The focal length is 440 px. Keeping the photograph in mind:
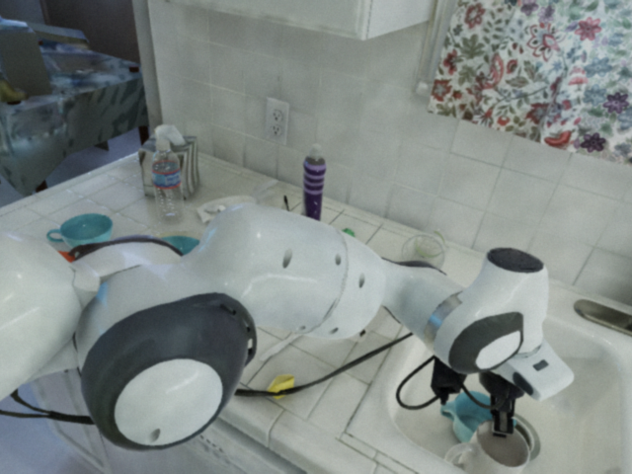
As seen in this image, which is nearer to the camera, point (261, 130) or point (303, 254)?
point (303, 254)

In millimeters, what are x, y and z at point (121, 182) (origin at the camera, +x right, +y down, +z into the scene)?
(-525, -148, 1179)

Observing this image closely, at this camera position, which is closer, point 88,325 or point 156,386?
point 156,386

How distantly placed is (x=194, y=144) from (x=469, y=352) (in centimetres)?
87.0

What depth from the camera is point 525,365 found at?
0.590m

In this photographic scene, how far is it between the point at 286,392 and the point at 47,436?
1309 mm

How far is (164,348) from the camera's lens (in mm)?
274

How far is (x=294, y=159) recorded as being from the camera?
3.864 ft

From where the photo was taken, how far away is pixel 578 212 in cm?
88.8

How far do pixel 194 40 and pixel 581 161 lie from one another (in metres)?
0.964

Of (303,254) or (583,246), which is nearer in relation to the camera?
(303,254)

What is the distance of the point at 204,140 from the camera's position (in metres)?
1.311

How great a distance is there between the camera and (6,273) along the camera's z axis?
0.904 ft

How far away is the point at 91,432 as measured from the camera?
46.03 inches

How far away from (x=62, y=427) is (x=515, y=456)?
49.01 inches

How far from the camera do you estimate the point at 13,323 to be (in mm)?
275

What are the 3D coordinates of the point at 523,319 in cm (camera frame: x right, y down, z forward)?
(26.4, 10.5, 55.8)
